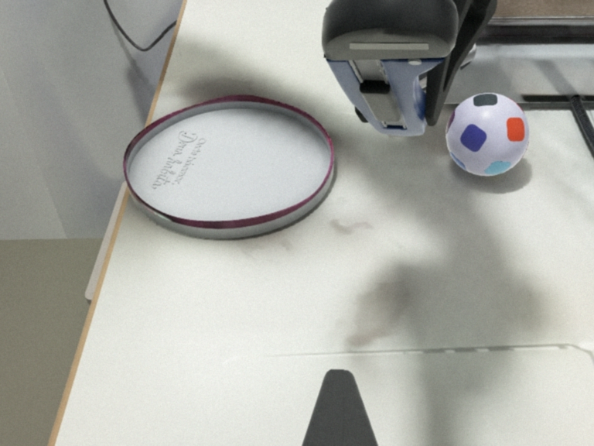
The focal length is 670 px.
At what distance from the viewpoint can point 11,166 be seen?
1459 mm

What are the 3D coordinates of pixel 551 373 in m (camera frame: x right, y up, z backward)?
(0.161, -0.095, -0.414)

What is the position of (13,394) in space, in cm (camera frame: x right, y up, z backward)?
(-53.9, -32.6, -130.2)

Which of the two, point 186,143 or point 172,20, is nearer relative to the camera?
point 186,143

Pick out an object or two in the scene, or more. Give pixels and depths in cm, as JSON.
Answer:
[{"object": "white ball", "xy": [497, 122], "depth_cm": 50.8}, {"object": "white round dish", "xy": [193, 149], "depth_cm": 59.0}]

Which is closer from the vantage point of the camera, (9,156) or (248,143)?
(248,143)

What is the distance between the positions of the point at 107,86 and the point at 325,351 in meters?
1.026

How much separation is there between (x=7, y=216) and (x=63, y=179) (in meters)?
0.188

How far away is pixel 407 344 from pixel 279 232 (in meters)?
0.138

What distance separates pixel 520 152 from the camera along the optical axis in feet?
1.709

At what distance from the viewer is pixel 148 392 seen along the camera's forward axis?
0.418 m

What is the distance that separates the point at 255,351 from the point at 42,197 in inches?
47.88

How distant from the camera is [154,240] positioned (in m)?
0.515

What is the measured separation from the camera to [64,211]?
1.548 m

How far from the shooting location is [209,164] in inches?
22.65

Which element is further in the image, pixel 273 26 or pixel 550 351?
pixel 273 26

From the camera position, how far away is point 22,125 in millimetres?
1386

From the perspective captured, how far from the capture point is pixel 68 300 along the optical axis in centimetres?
146.7
